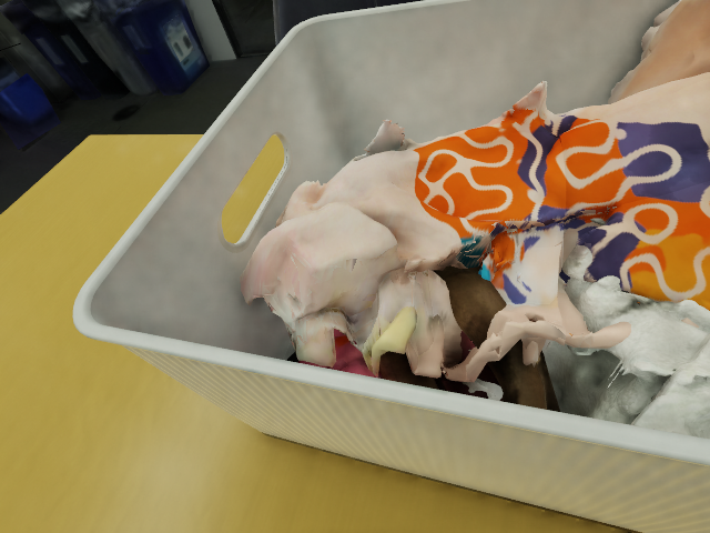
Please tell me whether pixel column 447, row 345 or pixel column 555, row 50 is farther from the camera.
Pixel column 555, row 50
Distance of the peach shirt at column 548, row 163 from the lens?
216 mm
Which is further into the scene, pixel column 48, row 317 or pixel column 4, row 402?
Pixel column 48, row 317
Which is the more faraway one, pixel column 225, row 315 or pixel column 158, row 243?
Pixel column 225, row 315
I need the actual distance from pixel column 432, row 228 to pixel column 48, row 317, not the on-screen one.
400 mm
